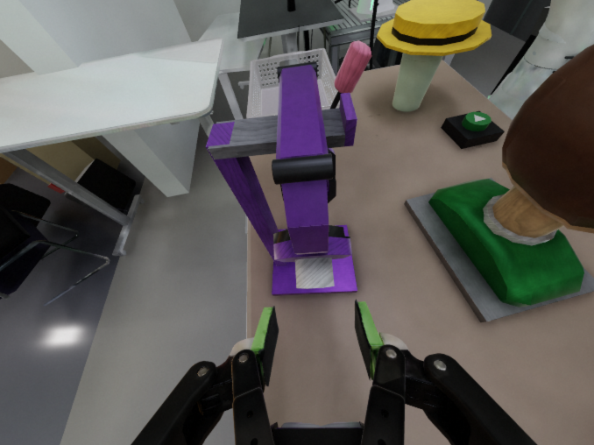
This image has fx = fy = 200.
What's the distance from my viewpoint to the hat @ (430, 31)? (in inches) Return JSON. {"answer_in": 13.6}
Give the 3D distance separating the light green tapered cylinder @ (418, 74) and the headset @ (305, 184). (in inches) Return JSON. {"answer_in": 20.0}
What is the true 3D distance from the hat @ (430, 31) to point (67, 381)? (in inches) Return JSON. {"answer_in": 78.2}
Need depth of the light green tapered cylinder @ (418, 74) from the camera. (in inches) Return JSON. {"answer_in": 16.8}
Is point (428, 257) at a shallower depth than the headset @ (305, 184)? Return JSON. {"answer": false}
